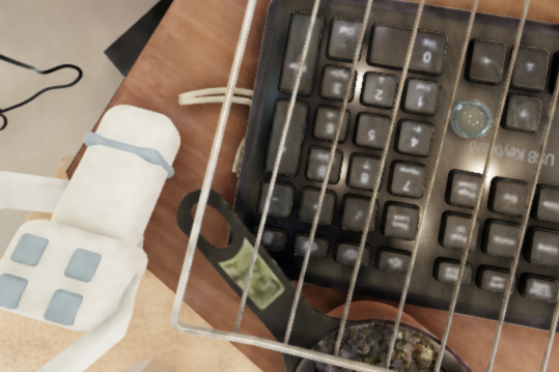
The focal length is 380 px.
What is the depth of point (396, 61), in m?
0.17
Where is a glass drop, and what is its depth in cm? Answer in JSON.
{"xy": [477, 119], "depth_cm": 16.2}
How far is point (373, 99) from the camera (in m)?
0.17
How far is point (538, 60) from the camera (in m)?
0.17
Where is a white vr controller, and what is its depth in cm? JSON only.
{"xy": [91, 220], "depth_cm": 14.6}
